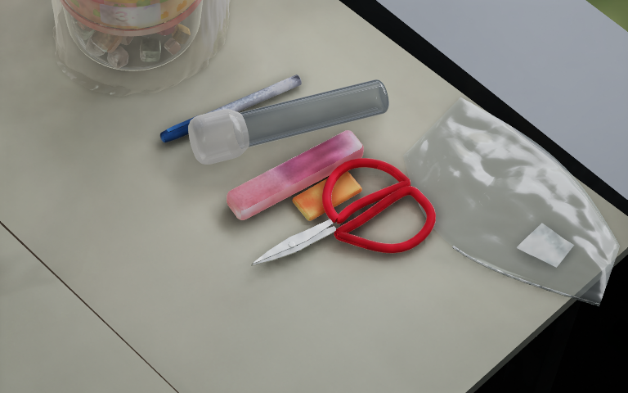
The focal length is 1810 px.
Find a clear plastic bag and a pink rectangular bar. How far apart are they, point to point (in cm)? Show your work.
Clear plastic bag: at (469, 172), depth ≈ 165.7 cm
Pink rectangular bar: at (322, 157), depth ≈ 164.4 cm
Difference across the image ≈ 13.5 cm
Depth difference = 165.7 - 164.4 = 1.3 cm
Straight-line distance = √(difference across the image² + depth difference²) = √(13.5² + 1.3²) = 13.6 cm
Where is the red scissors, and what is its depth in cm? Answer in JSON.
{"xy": [388, 192], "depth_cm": 163.7}
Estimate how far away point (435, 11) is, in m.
2.212
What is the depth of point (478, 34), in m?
2.196
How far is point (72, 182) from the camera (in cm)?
164.2
